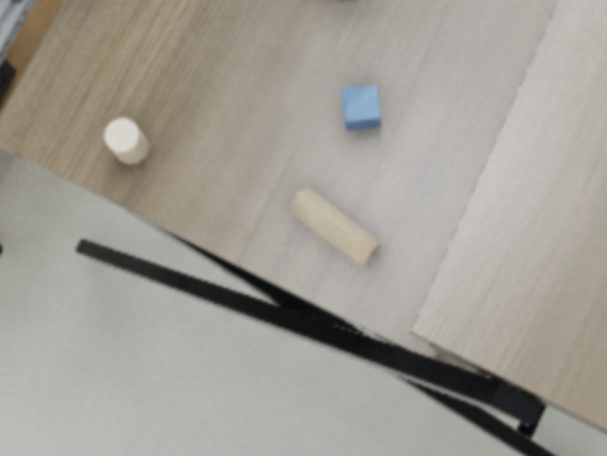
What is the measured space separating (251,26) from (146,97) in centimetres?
11.1

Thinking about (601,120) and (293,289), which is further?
(293,289)

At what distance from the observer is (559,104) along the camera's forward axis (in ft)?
3.804

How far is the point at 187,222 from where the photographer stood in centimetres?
130.8

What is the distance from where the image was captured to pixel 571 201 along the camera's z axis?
1146mm

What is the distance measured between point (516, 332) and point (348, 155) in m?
0.252

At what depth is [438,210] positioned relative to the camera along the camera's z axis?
1.294 metres

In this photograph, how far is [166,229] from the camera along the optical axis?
1310mm

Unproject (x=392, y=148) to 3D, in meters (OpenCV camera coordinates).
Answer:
(0.075, -0.067, 1.306)

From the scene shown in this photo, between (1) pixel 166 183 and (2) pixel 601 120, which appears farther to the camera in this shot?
(1) pixel 166 183

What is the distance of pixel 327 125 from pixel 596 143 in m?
0.257

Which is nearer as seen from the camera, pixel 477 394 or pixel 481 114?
pixel 477 394

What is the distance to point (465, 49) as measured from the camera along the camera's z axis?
1316mm

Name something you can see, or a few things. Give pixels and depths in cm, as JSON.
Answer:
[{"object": "cream triangular block", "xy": [346, 242], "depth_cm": 128.2}]

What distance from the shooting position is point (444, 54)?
1.317 m

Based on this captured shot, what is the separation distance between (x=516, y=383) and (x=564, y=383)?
0.035 m

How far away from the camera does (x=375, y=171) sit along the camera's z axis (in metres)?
1.304

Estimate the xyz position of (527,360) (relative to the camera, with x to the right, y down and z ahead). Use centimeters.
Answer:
(16.3, 9.6, 112.8)
